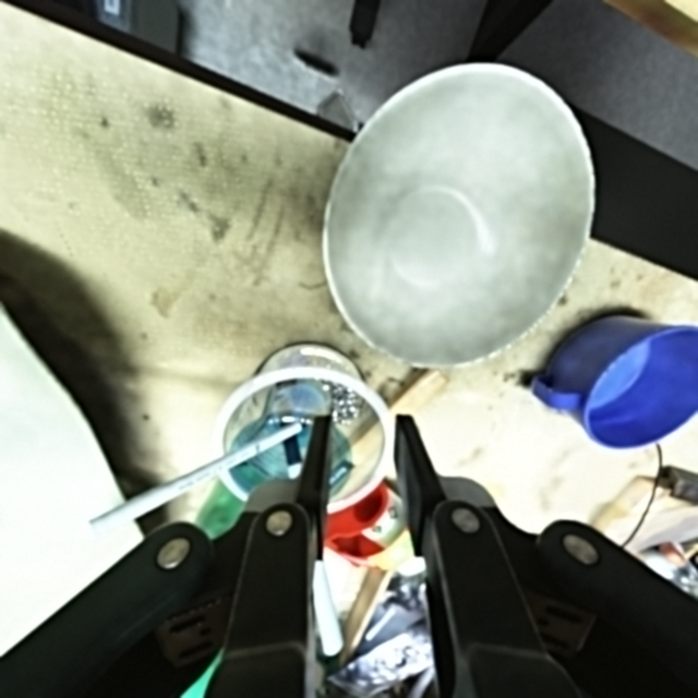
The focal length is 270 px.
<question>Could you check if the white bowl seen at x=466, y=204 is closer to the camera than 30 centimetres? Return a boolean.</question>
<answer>true</answer>
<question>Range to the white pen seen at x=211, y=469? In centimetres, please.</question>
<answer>Close to 13.2 centimetres.</answer>
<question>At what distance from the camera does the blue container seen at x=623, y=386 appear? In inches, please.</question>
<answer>It's roughly 9.9 inches from the lens.</answer>
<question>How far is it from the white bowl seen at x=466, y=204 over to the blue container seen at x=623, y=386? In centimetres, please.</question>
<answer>I get 23.3 centimetres.</answer>
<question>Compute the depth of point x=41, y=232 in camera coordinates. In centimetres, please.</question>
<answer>That's 16.3 centimetres.</answer>
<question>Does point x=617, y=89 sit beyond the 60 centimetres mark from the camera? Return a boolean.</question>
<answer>true</answer>
